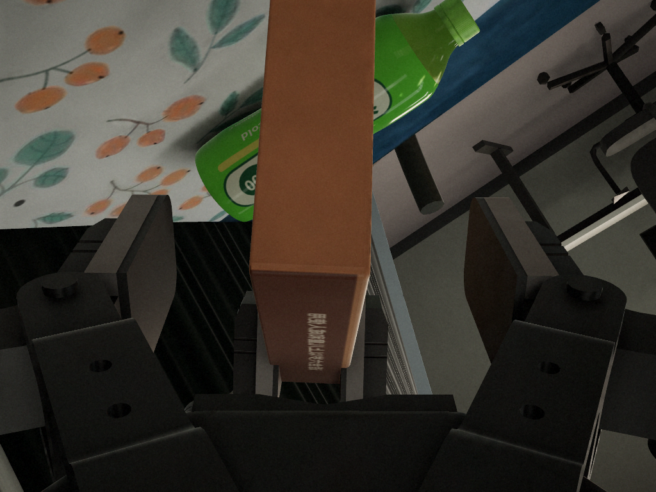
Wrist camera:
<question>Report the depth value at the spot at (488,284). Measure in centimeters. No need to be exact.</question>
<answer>14 cm</answer>
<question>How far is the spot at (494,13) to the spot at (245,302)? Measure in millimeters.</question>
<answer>478 mm</answer>
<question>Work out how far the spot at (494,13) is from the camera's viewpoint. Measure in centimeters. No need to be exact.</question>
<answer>63 cm</answer>
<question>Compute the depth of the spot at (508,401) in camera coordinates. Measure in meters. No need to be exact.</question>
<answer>0.08 m</answer>
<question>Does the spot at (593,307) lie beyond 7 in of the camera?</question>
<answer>no</answer>
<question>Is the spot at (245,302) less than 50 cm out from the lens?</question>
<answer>yes</answer>
